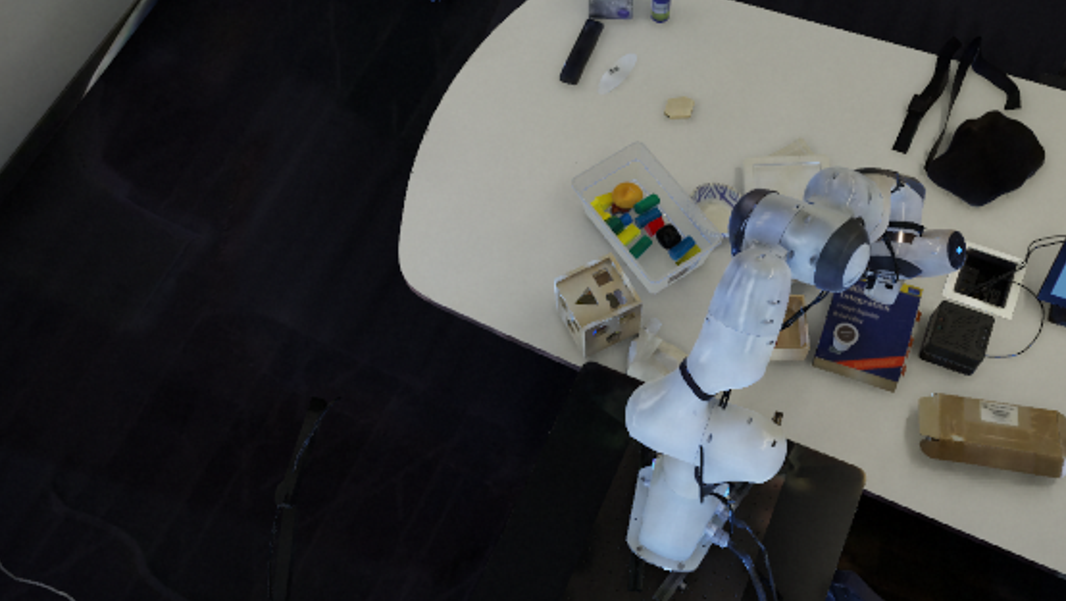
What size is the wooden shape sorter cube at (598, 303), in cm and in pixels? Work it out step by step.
Physical size ≈ 19.6 cm
Endpoints: (579, 265), (618, 342)
Apparent size = √((618 - 579)² + (342 - 265)²) = 86 px
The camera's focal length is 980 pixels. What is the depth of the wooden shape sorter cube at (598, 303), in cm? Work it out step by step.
Distance = focal length × physical size / apparent size = 980 × 19.6 / 86 = 223.3 cm
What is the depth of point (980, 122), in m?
2.32
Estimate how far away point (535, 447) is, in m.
2.89
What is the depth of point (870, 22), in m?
3.47
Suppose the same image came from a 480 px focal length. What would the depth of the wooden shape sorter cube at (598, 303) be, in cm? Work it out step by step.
Distance = focal length × physical size / apparent size = 480 × 19.6 / 86 = 109.4 cm
